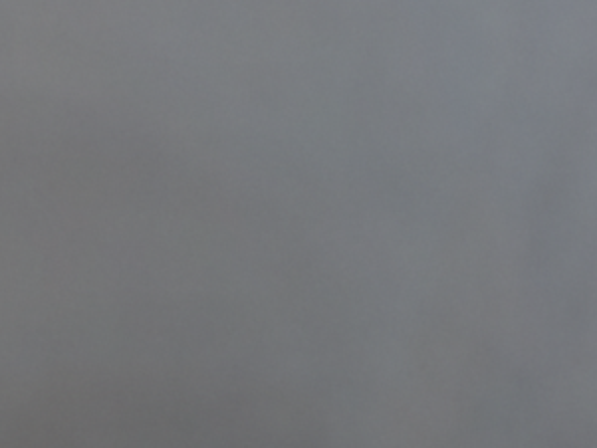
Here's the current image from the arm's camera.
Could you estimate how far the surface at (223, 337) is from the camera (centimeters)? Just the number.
4.7
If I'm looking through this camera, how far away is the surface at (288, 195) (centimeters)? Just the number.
4.8
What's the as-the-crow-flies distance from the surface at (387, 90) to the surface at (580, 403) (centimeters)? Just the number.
1.1
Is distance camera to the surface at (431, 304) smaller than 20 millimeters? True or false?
False
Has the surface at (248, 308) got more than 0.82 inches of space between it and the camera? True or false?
True
